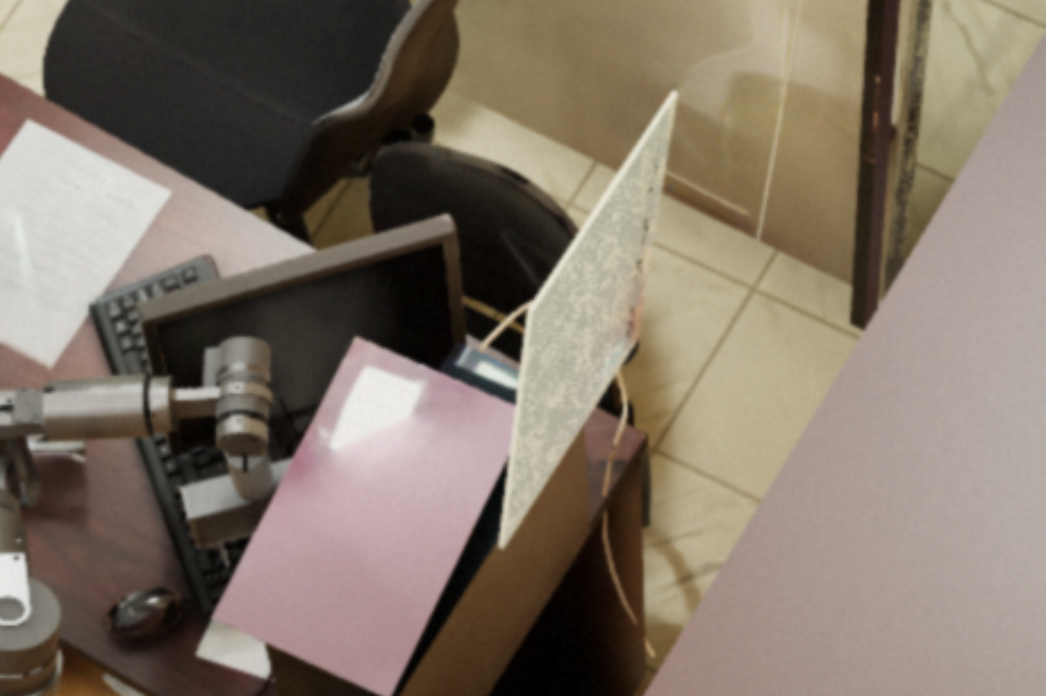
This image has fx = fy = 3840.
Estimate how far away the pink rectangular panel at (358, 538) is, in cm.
444.4
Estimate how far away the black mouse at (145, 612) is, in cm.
451.5
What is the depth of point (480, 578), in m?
4.220
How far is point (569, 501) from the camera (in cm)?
442.5
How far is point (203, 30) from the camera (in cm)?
526.1
